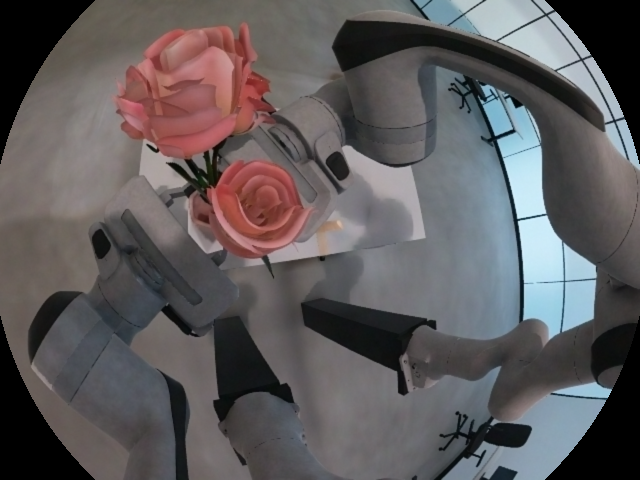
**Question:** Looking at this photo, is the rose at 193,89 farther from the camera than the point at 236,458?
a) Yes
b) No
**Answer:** b

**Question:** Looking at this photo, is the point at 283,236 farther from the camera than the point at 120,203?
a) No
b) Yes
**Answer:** a

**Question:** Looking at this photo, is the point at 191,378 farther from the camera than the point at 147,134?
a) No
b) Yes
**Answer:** b

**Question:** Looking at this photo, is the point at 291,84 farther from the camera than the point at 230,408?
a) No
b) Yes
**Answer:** b

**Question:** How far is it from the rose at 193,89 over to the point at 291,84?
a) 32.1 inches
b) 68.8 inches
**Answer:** b

